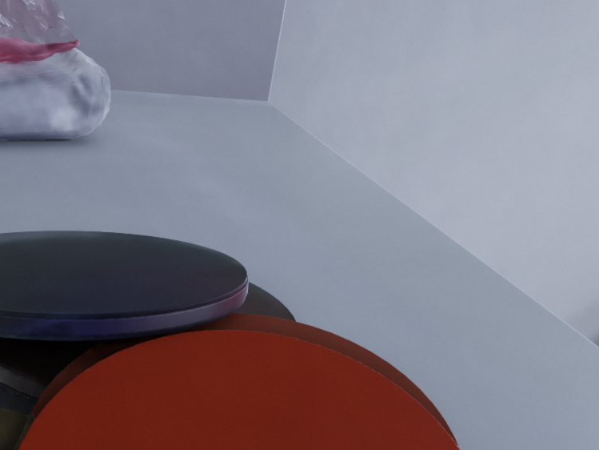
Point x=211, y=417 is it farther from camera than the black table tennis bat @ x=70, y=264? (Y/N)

N

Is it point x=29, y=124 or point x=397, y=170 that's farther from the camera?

point x=397, y=170

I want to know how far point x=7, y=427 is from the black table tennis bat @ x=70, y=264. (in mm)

approx. 95 millimeters

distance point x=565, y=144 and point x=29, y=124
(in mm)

approx. 782 millimeters

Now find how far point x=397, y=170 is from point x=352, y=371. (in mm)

approx. 757 millimeters

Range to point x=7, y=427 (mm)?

approx. 271 millimeters

